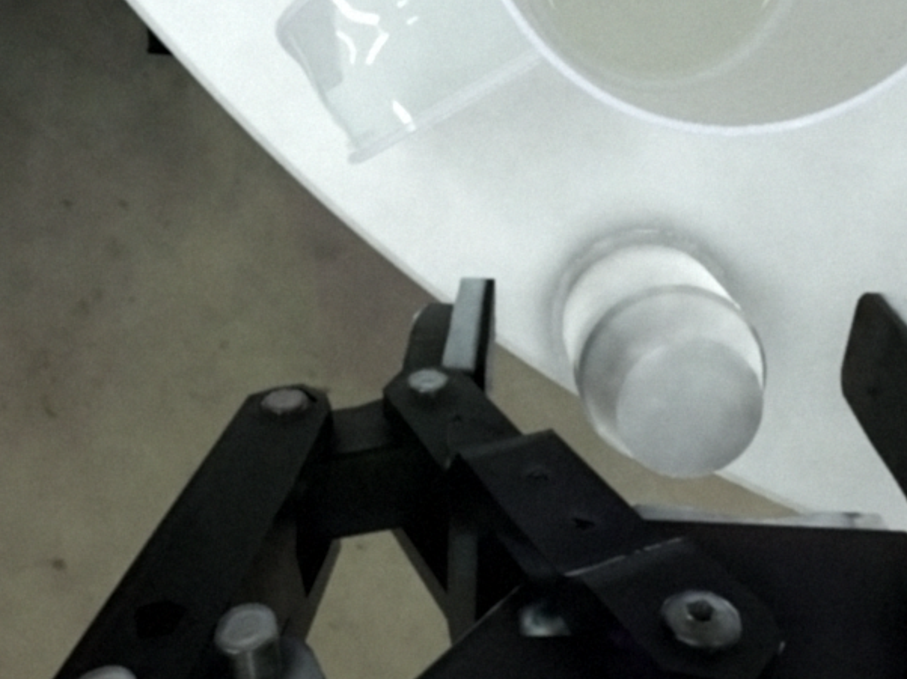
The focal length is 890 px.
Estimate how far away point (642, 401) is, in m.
0.16
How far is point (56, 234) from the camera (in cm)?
95.7
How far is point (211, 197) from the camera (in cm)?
94.5
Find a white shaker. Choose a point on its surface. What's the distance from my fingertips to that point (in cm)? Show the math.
Where the fingertips would meet: pixel (666, 314), depth: about 17.3 cm
White shaker: pixel (705, 377), depth: about 16.0 cm
Forward = object depth - fingertip depth = 16.0 - 17.3 = -1.3 cm
Right of the fingertips: about 0.5 cm
Down from the fingertips: about 1.2 cm
Total distance = sqrt(forward^2 + right^2 + down^2) = sqrt((-1.3)^2 + 0.5^2 + 1.2^2) = 1.8 cm
